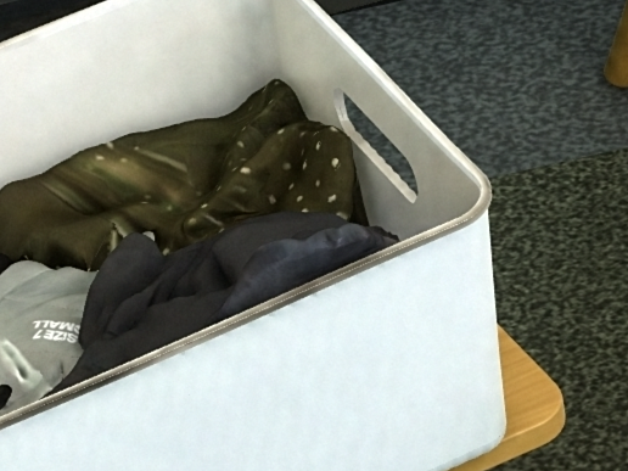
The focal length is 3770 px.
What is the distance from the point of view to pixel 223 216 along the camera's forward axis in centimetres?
202.4

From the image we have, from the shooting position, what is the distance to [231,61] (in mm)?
2082

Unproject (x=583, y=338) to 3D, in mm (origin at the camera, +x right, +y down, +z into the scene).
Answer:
(220, 85, 3087)

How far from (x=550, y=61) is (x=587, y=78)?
0.147 feet

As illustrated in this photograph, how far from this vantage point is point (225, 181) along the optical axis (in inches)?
79.66

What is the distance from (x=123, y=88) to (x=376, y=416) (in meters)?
0.283

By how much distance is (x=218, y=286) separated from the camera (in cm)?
192.8

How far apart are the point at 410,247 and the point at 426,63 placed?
1.617 metres

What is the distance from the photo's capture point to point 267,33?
2070mm

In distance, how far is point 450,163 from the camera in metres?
1.880

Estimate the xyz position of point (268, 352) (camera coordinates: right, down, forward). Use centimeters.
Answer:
(-2.2, 5.6, 181.8)

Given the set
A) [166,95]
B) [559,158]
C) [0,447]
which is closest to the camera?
[0,447]

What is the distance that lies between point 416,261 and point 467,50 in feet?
5.311

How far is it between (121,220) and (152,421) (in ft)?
0.816

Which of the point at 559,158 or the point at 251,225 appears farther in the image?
the point at 559,158

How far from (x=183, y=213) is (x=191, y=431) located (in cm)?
24.3

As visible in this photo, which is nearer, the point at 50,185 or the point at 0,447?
the point at 0,447

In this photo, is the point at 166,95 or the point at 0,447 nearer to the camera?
the point at 0,447

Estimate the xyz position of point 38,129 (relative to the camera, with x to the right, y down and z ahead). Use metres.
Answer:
(-0.150, -0.058, 2.048)

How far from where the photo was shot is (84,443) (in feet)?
5.891

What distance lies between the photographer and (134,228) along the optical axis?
6.702ft

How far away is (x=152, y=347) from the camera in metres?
1.903

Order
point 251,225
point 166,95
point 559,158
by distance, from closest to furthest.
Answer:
point 251,225
point 166,95
point 559,158
